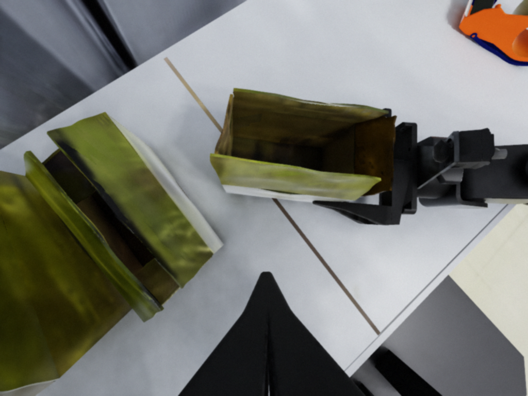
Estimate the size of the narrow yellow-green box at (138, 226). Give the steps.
True size ≈ 15.1 cm
Edges: (61, 127), (184, 286)
Size in the image = √((184 - 61)² + (286 - 127)²) = 201 px
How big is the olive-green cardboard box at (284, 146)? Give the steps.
True size ≈ 14.7 cm
Edges: (218, 138), (393, 159)
Size in the image = √((393 - 218)² + (159 - 138)²) = 176 px
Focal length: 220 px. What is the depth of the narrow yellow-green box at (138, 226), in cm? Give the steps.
Depth = focal length × true size / size in the image = 220 × 15.1 / 201 = 16.5 cm
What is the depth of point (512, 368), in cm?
53.5
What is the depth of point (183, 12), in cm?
27.7
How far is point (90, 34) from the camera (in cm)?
27.1
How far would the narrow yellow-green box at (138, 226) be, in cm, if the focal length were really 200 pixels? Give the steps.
Depth = focal length × true size / size in the image = 200 × 15.1 / 201 = 15.0 cm
